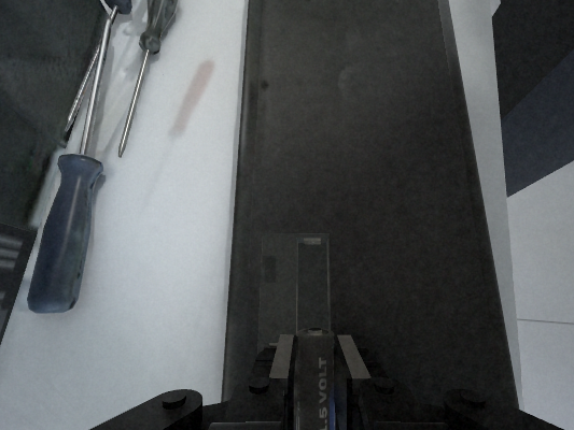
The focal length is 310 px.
Prompt: Need depth of the grey blue screwdriver at (70, 117) from the camera.
Response: About 20.9 centimeters.

Prompt: Need depth of the large dark blue screwdriver at (56, 247) from the camera.
Response: About 17.0 centimeters.

Prompt: Need depth of the spot at pixel (437, 120) from the camera.
Response: About 16.3 centimeters.

